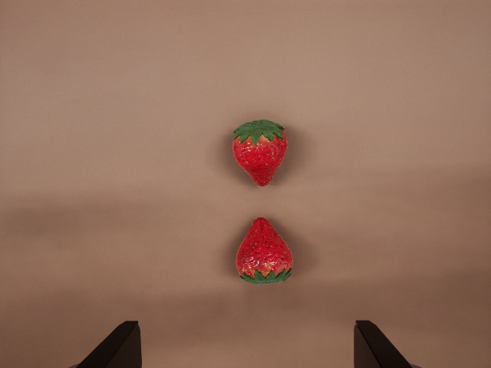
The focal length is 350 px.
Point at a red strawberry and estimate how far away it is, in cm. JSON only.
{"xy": [265, 255], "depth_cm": 19.4}
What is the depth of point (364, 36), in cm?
20.7
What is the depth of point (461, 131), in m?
0.212
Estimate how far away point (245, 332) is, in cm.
23.4
